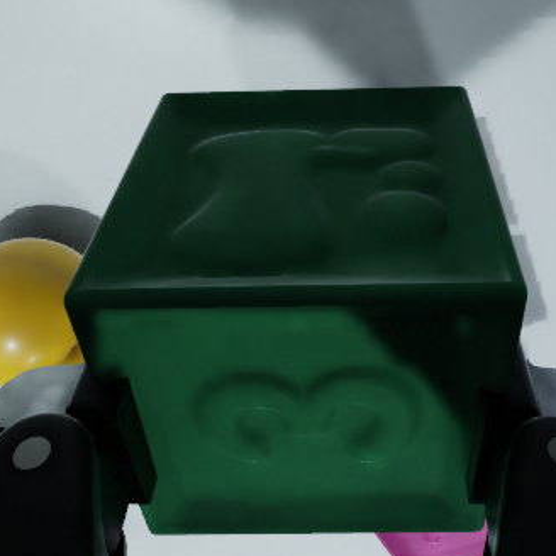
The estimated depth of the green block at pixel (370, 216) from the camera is 3.7 inches.
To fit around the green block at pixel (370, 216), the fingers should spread 2.1 inches.
